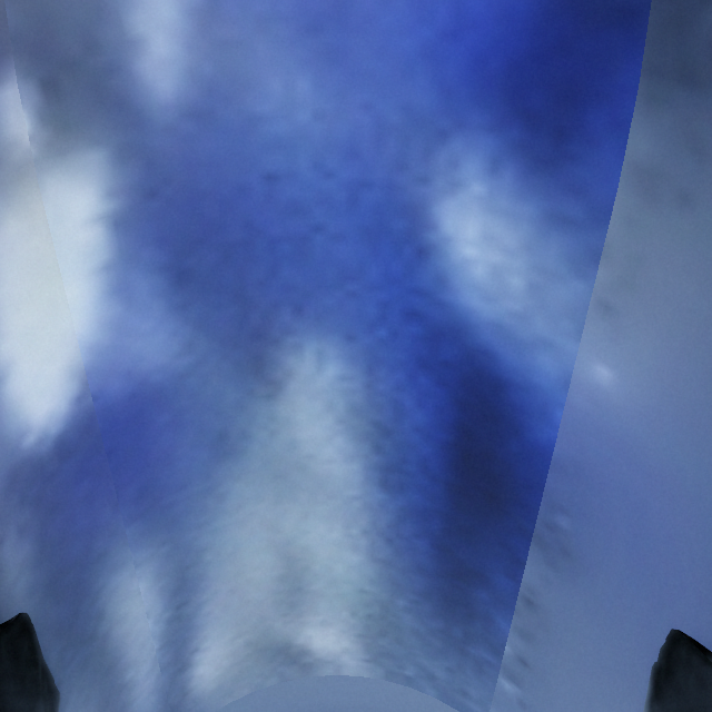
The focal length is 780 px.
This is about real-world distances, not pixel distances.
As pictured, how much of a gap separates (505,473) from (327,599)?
0.04 metres

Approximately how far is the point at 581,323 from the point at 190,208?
0.04m

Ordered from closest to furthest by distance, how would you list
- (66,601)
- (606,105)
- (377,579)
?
1. (606,105)
2. (66,601)
3. (377,579)

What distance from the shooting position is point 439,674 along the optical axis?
118 millimetres

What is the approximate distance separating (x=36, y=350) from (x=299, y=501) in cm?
4.2

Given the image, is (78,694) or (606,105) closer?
(606,105)

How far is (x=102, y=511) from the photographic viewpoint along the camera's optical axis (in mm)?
83

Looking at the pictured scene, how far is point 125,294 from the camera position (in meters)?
0.07

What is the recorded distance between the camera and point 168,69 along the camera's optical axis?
0.06 m

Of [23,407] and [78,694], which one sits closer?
[23,407]

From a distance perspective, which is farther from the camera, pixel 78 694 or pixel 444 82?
pixel 78 694

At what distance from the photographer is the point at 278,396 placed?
0.09 metres

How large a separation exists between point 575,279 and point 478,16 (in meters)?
0.02

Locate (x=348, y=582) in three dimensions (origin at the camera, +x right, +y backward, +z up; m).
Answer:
(-0.001, -0.110, -0.032)

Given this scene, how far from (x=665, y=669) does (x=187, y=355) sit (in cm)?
5.6

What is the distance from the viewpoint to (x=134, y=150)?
6.5 centimetres

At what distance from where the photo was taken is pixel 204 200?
71mm

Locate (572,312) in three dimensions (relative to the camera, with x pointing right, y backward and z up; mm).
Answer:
(20, -72, 4)

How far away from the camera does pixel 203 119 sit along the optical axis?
66 millimetres

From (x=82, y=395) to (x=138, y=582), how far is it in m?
0.03

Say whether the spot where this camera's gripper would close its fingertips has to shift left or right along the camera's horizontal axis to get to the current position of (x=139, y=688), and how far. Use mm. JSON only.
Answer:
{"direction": "left", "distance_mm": 27}

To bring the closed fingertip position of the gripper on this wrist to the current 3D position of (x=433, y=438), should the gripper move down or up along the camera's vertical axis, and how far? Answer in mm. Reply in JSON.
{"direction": "up", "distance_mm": 22}

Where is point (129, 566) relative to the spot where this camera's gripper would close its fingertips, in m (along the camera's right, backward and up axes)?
(-0.025, -0.008, 0.007)

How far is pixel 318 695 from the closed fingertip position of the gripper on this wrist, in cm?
4.7

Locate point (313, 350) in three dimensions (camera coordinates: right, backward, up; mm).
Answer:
(-5, -84, 1)

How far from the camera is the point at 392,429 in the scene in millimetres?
91

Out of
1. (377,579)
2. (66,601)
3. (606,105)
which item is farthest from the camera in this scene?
(377,579)
